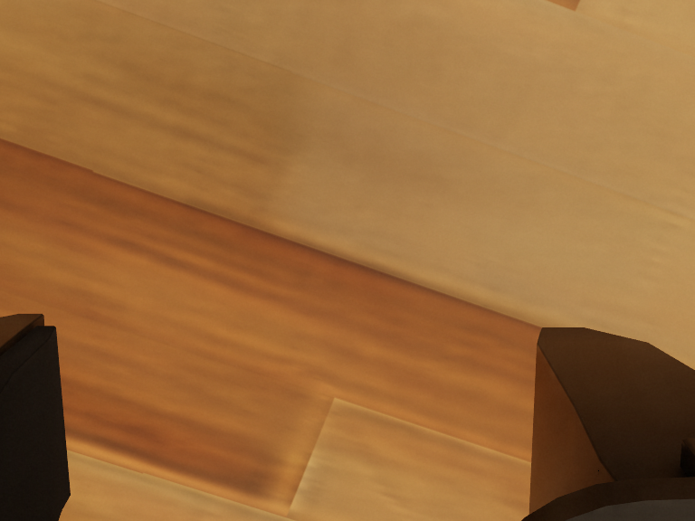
Need to know how much deeper the point at x=661, y=314 is than the point at x=681, y=433. (Unit: inches) 5.0 inches
From where this photo was taken, how far away is the point at x=388, y=202 (inches)? 8.0 inches
Check whether the distance from the camera to the point at x=138, y=238 is below 3 inches. no
Give me the range from the camera to the point at x=258, y=63. (Unit: inches) 7.7 inches
What's the z-distance of the point at x=138, y=354 from the camera (inches)? 8.5 inches
Camera-to-point at x=113, y=141 range (inches)? 7.9 inches
What's the spatial distance between the point at x=113, y=141 and the point at x=661, y=314 (inches)? 4.5 inches
